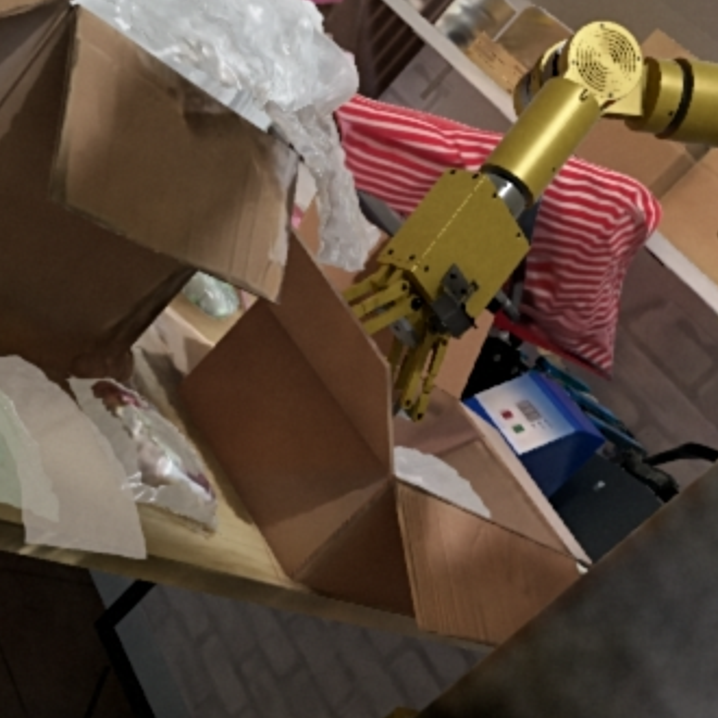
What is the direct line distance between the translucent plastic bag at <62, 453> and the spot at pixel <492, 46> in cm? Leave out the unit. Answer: 117.2
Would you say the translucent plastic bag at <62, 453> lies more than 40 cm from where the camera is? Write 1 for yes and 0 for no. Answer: 1
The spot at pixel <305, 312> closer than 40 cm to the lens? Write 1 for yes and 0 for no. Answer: 0
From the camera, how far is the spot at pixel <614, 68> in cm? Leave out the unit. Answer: 91.9
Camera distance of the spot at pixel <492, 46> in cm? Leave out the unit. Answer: 162.1
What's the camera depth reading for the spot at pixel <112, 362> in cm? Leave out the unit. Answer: 74.0
